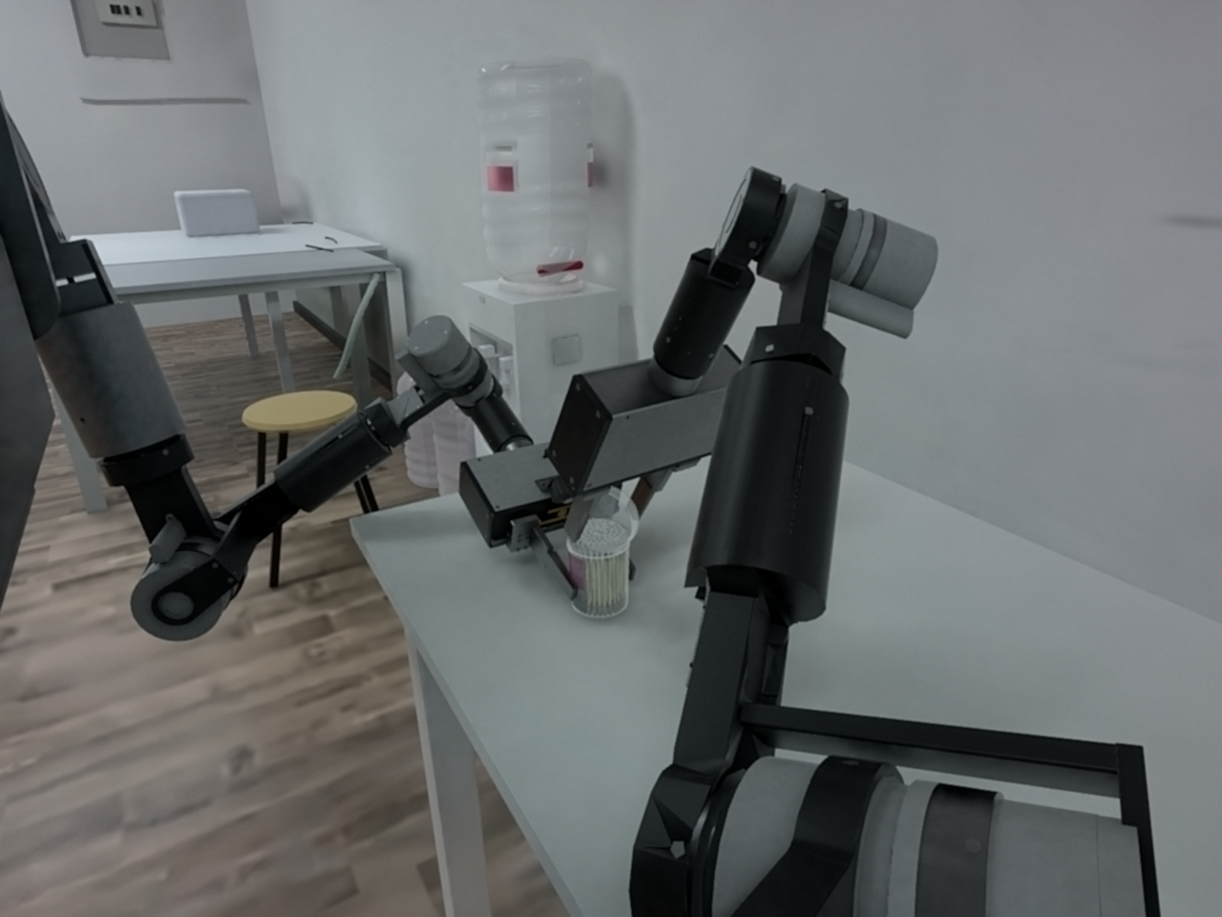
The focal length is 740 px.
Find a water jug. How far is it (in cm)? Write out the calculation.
Location: (550, 235)
Endpoints: (481, 169), (592, 169)
Size in the image = 592 - 481 = 111 px
Physical size ≈ 25.2 cm
Depth = focal length × physical size / size in the image = 740 × 25.2 / 111 = 168.0 cm
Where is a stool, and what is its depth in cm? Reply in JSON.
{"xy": [260, 414], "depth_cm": 208.0}
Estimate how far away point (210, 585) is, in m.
0.69
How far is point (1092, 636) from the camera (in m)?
0.63
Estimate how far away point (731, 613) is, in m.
0.30
